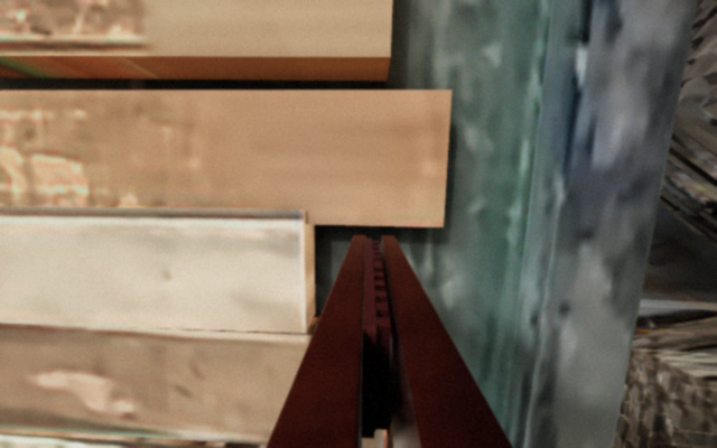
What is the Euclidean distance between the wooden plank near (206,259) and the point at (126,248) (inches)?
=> 1.4 in.
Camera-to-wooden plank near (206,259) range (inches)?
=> 4.0 in.
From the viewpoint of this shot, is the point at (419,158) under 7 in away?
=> Yep.
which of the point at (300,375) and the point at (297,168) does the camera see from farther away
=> The point at (297,168).
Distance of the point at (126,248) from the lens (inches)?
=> 4.1 in.
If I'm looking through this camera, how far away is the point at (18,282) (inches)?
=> 4.3 in.
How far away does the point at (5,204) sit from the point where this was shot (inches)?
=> 4.2 in.
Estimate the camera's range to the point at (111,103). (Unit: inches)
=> 3.9 in.
